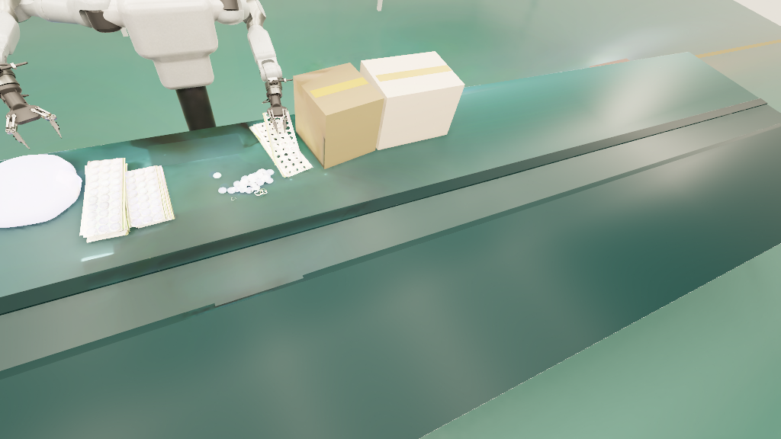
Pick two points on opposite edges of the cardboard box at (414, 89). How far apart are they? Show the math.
Real span ≈ 40.4 cm
Edges: (407, 54), (425, 139)
Apparent span = sqrt((425 - 407)^2 + (139 - 54)^2) = 87 px
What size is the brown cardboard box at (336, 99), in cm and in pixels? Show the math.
Real span ≈ 40.2 cm
Edges: (329, 67), (350, 159)
Apparent span = sqrt((350 - 329)^2 + (159 - 67)^2) = 94 px
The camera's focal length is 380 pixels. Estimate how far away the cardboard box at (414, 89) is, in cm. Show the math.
Depth = focal length * real span / apparent span = 380 * 40.4 / 87 = 176.5 cm
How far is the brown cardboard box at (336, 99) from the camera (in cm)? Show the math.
Depth = focal length * real span / apparent span = 380 * 40.2 / 94 = 162.5 cm
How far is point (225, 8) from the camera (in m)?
1.515
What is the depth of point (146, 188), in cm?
148.6
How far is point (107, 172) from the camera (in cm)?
146.9
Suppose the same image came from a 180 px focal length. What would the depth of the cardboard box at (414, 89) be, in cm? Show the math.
Depth = focal length * real span / apparent span = 180 * 40.4 / 87 = 83.6 cm
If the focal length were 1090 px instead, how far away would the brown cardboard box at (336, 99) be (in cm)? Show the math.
Depth = focal length * real span / apparent span = 1090 * 40.2 / 94 = 466.1 cm
